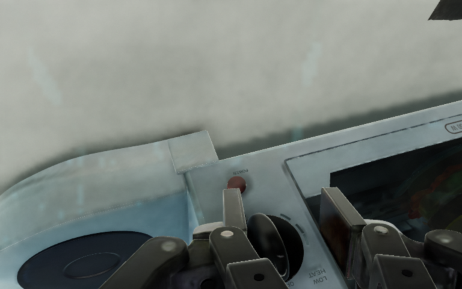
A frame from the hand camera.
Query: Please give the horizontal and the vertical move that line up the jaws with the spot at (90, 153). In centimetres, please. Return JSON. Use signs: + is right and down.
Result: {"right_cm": -10.1, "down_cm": -0.5}
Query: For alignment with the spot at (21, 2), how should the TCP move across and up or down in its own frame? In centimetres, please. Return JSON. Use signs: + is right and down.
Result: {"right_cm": -10.4, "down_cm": -8.7}
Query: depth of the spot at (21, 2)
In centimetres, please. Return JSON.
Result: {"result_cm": 15.5}
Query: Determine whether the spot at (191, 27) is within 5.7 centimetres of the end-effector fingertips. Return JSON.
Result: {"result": false}
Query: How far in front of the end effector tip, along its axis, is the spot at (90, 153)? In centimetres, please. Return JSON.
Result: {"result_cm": 7.1}
